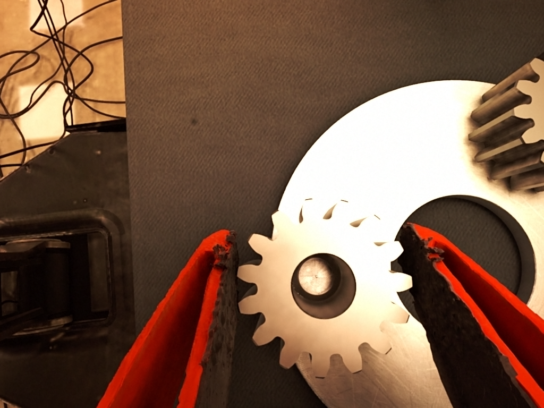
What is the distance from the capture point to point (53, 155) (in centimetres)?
74.3

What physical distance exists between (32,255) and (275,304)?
0.65 metres

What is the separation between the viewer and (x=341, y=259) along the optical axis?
85 mm

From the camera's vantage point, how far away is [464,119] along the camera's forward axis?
131 mm

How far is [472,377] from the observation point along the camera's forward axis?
0.06m

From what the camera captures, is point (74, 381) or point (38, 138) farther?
point (38, 138)

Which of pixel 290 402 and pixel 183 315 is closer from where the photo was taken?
pixel 183 315

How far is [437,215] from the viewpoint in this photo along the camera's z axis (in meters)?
0.14

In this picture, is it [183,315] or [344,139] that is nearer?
[183,315]

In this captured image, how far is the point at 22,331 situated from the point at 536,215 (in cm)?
77.6

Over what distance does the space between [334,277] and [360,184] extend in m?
0.04

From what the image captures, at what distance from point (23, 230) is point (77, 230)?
11.7 centimetres

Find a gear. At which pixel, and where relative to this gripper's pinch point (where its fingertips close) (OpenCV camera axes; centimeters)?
(353, 254), offset (0.7, -0.3, -1.5)

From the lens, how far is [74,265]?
2.430 feet

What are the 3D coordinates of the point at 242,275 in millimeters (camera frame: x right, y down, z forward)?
(-7, 17, 85)

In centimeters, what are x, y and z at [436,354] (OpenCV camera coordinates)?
(3.4, 3.1, 7.3)

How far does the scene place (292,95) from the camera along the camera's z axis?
14.2cm

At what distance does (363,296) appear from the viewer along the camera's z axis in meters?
0.08
